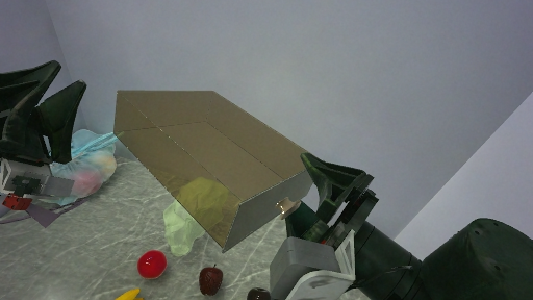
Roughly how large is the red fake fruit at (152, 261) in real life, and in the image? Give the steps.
Actual size ~ 7.0 cm
Opposite edges: (152, 250), (152, 278)
Apparent size = 278 - 250 = 28 px
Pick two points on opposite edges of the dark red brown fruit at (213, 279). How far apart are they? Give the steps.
Actual size ~ 6.1 cm
Opposite edges: (199, 279), (222, 279)
Apparent size = 222 - 199 = 23 px
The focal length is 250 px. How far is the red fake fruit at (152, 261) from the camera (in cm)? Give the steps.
Distance from the camera = focal length * actual size / apparent size = 250 * 7.0 / 28 = 62.5 cm
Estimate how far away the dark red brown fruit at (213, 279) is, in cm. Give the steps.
Distance from the camera = focal length * actual size / apparent size = 250 * 6.1 / 23 = 66.3 cm
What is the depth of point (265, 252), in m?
0.790
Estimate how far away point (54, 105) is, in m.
0.370
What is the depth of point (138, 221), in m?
0.789
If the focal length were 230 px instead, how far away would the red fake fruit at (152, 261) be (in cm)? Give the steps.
Distance from the camera = focal length * actual size / apparent size = 230 * 7.0 / 28 = 57.5 cm
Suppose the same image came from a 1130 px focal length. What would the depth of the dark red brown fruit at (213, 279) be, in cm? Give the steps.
Distance from the camera = focal length * actual size / apparent size = 1130 * 6.1 / 23 = 299.7 cm
